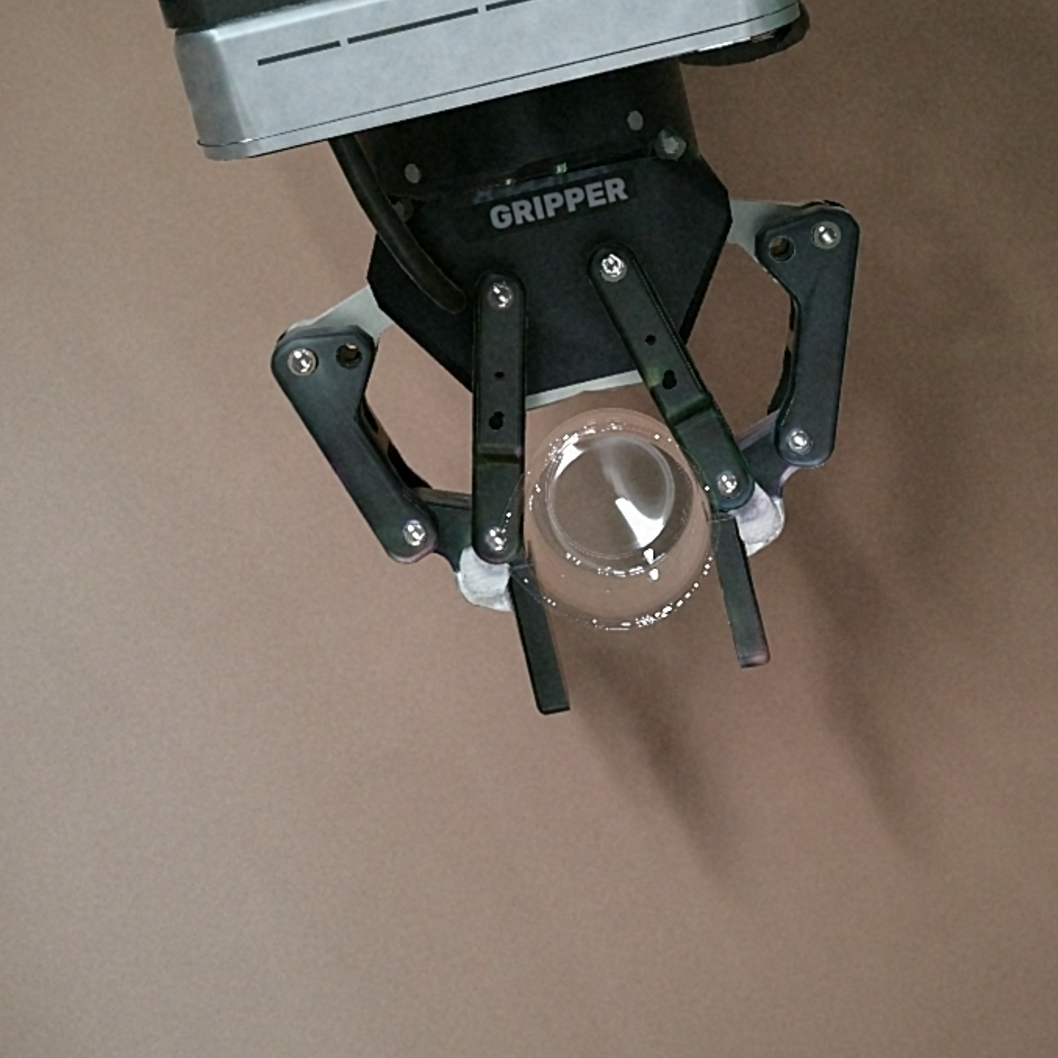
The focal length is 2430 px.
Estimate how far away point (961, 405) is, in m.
0.70
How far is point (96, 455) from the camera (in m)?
0.71
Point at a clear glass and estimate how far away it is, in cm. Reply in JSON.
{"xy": [613, 477], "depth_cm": 58.8}
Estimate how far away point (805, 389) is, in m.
0.55
